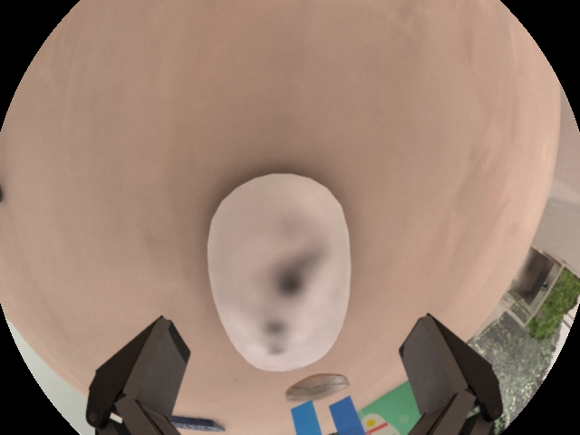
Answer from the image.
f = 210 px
How far does the white computer mouse located at (297, 224) lie from the point of view of this shot?
(A) 0.108 metres (B) 0.063 metres
(B)
what is distance of point (262, 217) to the camera
(A) 0.122 metres (B) 0.062 metres (C) 0.238 metres
(B)
Depth to point (331, 310), please.
(A) 0.114 metres (B) 0.075 metres
(B)
Estimate the camera's range to point (284, 307).
(A) 0.035 metres (B) 0.068 metres
(B)
does the camera sit more than 0.06 metres from point (234, 337)
(A) No (B) Yes
(B)
How far does the camera sit from point (306, 334)?
(A) 0.077 metres (B) 0.052 metres (C) 0.035 metres
(A)
